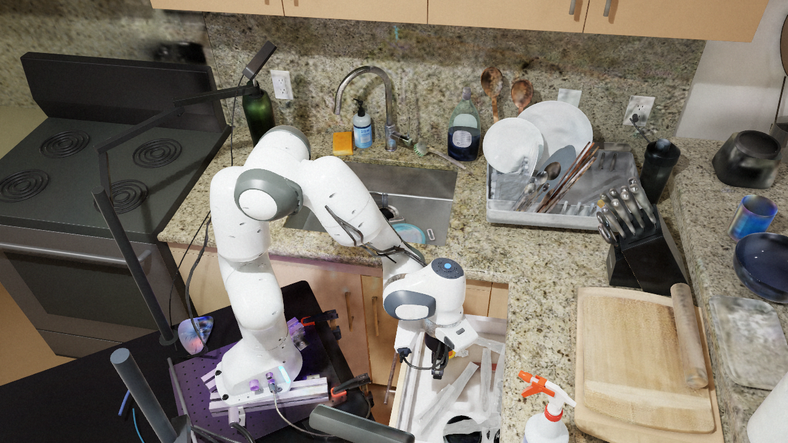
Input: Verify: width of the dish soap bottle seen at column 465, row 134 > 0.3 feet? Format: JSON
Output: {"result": true}
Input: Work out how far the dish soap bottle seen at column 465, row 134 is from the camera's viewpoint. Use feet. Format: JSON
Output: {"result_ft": 6}
